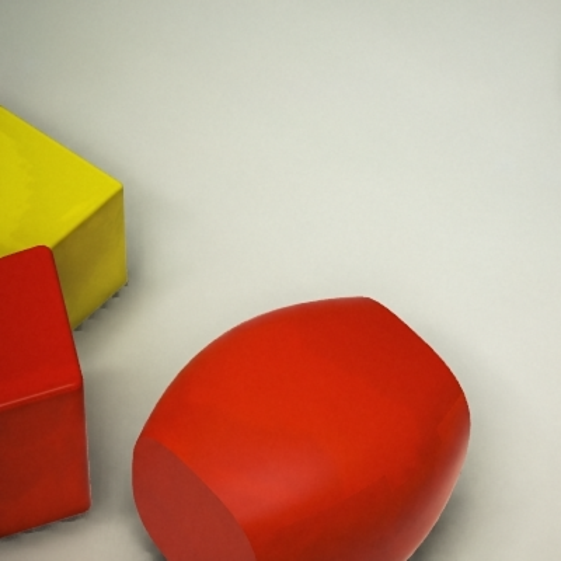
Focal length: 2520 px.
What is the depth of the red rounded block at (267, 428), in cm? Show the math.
True size ≈ 5.5 cm
Edge pixels: (143, 428), (469, 428)
Apparent size = 469 − 143 = 326 px
Depth = focal length × true size ÷ apparent size = 2520 × 5.5 ÷ 326 = 42.5 cm
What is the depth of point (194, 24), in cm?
53.0
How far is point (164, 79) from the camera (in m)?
0.519
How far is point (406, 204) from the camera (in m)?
0.502
